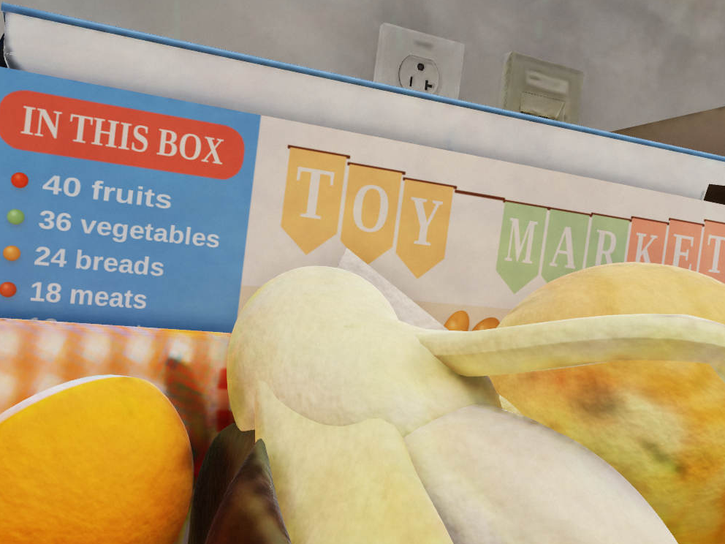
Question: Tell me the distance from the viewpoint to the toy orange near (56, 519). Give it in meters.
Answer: 0.127 metres.

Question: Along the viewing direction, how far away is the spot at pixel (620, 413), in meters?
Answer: 0.153 metres.

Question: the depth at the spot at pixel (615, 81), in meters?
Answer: 0.608 metres.

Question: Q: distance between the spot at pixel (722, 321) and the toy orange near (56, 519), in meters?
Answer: 0.146 metres.

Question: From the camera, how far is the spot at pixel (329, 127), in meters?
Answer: 0.222 metres.

